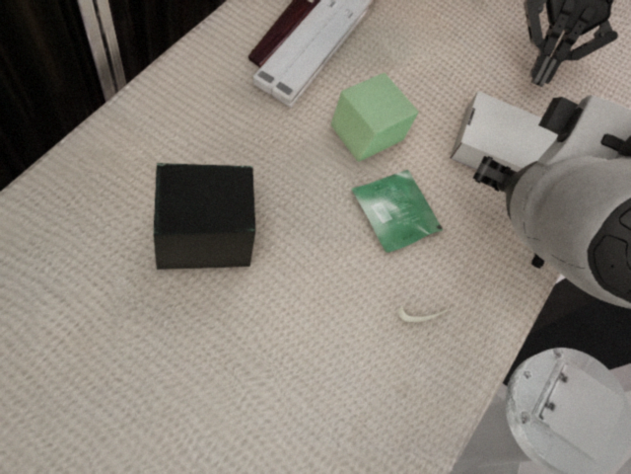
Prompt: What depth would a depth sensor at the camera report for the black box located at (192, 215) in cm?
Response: 58.7 cm

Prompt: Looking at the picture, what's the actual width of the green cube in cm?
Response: 9.9 cm

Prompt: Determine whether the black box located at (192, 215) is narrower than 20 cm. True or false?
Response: True

